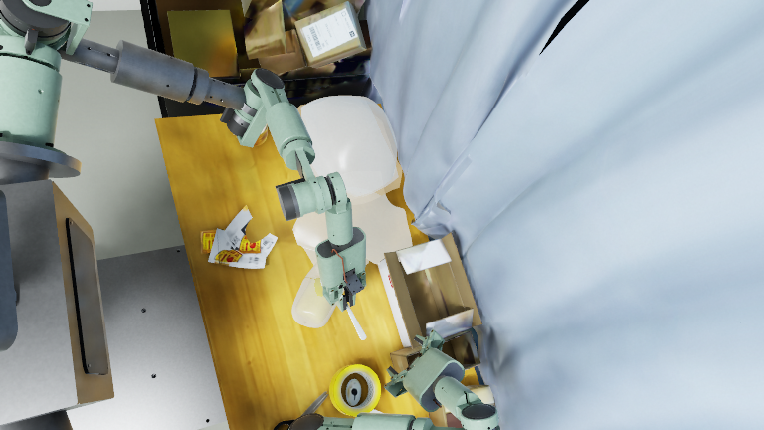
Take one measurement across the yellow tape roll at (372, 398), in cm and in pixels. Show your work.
True size ≈ 11.9 cm
Edges: (329, 390), (381, 390)
Apparent size = 381 - 329 = 52 px
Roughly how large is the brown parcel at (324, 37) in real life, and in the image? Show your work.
True size ≈ 16.3 cm
Edges: (301, 46), (360, 24)
Apparent size = √((360 - 301)² + (46 - 24)²) = 63 px
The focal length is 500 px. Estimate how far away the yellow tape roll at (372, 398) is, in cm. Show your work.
Distance = focal length × true size / apparent size = 500 × 11.9 / 52 = 114.4 cm
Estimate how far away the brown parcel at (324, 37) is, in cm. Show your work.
Distance = focal length × true size / apparent size = 500 × 16.3 / 63 = 129.4 cm
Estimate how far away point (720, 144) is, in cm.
51.6
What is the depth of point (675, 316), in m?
0.653
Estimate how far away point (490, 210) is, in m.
1.041
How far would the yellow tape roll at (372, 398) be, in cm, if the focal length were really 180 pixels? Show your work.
Distance = focal length × true size / apparent size = 180 × 11.9 / 52 = 41.2 cm
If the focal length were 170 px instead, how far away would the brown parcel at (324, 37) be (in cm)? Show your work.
Distance = focal length × true size / apparent size = 170 × 16.3 / 63 = 44.0 cm
